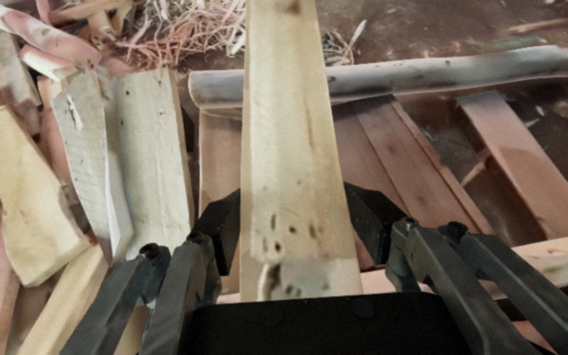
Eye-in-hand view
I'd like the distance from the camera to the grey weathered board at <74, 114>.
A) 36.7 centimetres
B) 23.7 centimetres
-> B
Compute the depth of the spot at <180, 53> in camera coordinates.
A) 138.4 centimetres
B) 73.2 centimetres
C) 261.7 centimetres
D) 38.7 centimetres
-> D
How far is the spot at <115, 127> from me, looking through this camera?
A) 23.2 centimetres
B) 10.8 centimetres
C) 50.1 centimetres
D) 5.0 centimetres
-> A
